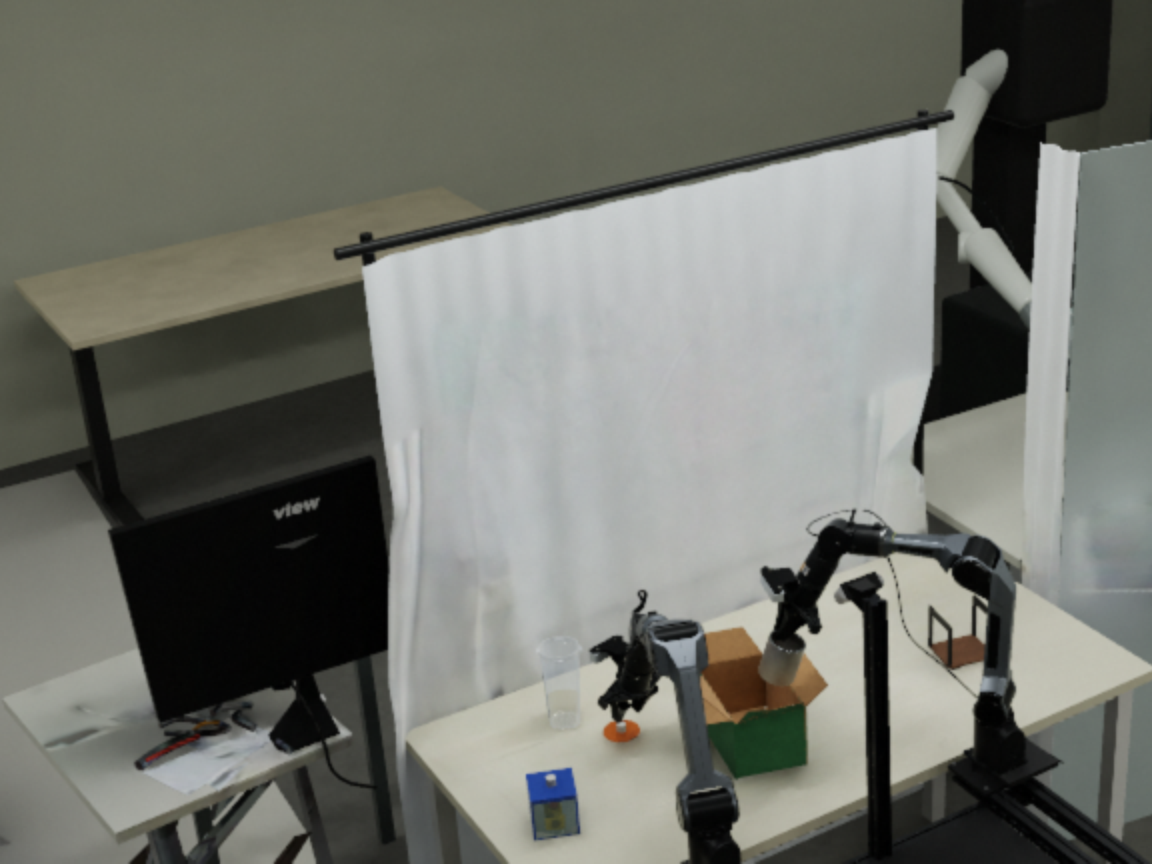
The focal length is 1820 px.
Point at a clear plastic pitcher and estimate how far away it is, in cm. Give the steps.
Pixel: (567, 681)
Edges: (559, 636), (559, 727)
Apparent size = 727 - 636 = 91 px
True size: about 18.0 cm
Depth = focal length * true size / apparent size = 1820 * 18.0 / 91 = 360.0 cm
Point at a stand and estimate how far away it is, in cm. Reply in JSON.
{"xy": [975, 651], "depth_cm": 375.0}
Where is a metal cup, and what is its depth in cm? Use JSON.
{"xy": [775, 669], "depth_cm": 333.1}
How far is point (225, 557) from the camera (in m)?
3.427
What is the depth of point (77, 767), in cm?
355.0
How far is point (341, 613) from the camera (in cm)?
359.9
